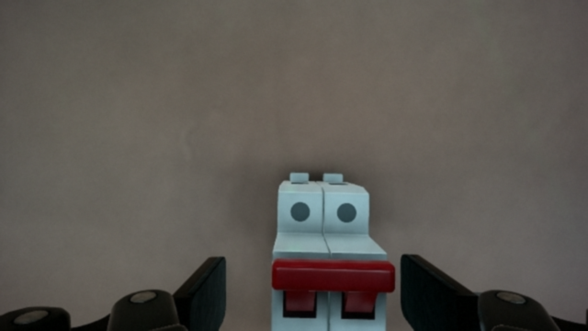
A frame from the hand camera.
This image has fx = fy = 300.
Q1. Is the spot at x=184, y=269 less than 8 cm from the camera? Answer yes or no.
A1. No.

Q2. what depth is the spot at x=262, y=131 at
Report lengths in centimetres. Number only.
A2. 16.5

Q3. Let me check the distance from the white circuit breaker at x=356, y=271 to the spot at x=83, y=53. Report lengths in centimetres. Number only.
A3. 18.3

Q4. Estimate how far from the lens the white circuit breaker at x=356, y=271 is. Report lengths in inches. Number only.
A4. 3.2

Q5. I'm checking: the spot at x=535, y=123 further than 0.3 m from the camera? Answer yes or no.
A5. No.

